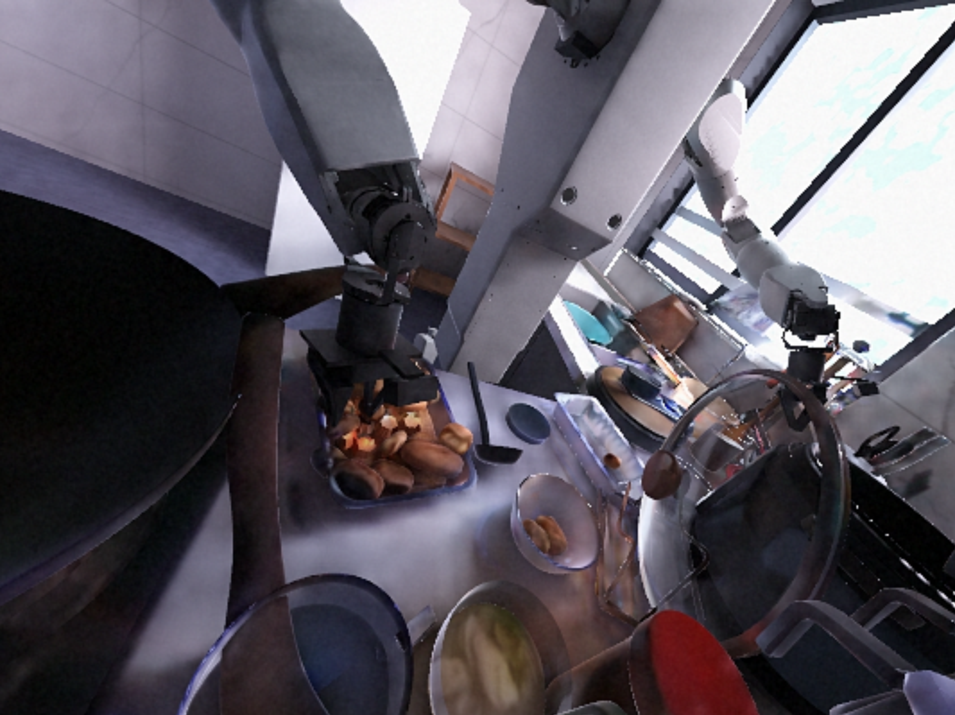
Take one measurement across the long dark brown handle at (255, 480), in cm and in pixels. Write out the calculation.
Actual size ≈ 20.1 cm
Edges: (255, 601), (257, 313)
Size in pixels = √((257 − 255)² + (601 − 313)²) = 288 px
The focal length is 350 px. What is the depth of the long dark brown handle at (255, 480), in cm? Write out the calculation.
Distance from the camera = focal length × actual size ÷ size in pixels = 350 × 20.1 ÷ 288 = 24.4 cm
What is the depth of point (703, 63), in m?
0.536
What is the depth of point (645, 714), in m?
0.234
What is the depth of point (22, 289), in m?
0.278
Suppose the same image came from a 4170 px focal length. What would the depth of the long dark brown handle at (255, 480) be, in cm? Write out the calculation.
Distance from the camera = focal length × actual size ÷ size in pixels = 4170 × 20.1 ÷ 288 = 291.0 cm
